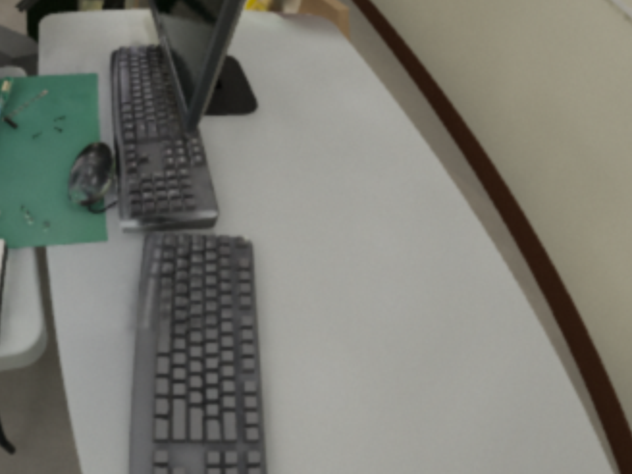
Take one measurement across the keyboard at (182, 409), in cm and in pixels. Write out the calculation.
True span ≈ 15.3 cm
Endpoints: (131, 409), (263, 409)
Apparent span = 263 - 131 = 132 px
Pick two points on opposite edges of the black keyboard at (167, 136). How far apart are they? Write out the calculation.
True span ≈ 14.0 cm
Endpoints: (114, 140), (200, 135)
Apparent span = √((200 - 114)² + (140 - 135)²) = 86 px
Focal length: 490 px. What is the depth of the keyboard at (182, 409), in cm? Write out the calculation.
Depth = focal length × true span / apparent span = 490 × 15.3 / 132 = 56.8 cm
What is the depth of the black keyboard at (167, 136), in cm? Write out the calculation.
Depth = focal length × true span / apparent span = 490 × 14.0 / 86 = 79.8 cm
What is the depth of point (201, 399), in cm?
53.5
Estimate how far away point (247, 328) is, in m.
0.604
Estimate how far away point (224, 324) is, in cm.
59.7
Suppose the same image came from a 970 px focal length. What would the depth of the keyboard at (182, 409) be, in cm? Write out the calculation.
Depth = focal length × true span / apparent span = 970 × 15.3 / 132 = 112.4 cm
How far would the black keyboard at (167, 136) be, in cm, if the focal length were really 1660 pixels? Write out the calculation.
Depth = focal length × true span / apparent span = 1660 × 14.0 / 86 = 270.2 cm
